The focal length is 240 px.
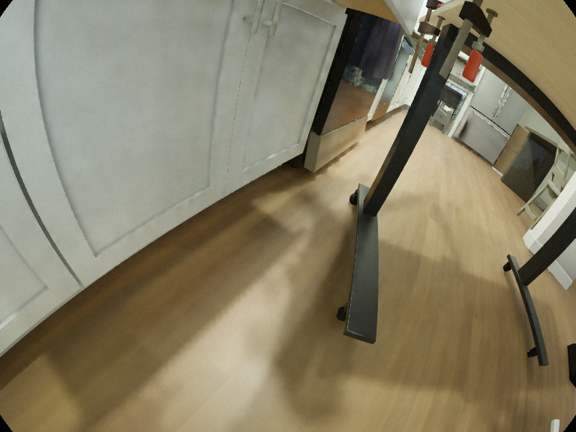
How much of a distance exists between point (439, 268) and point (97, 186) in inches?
44.46

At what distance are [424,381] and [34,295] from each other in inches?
37.78

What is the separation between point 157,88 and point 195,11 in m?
0.15

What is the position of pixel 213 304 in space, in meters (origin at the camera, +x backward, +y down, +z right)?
(-0.558, 0.223, -0.187)

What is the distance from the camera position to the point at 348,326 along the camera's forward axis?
50.0cm

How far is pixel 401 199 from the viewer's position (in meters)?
1.17

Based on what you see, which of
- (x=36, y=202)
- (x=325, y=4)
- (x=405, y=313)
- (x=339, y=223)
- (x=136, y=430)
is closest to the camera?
(x=36, y=202)

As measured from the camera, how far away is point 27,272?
9.23 inches

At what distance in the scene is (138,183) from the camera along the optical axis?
0.40 metres

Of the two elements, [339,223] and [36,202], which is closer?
[36,202]

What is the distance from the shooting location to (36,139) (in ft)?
0.59

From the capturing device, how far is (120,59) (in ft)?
0.77

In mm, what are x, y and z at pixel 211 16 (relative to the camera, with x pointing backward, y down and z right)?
(-304, -349, -134)

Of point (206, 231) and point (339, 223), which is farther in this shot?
point (339, 223)

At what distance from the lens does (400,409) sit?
0.43 m

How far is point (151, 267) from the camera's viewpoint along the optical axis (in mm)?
579

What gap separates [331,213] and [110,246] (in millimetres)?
763
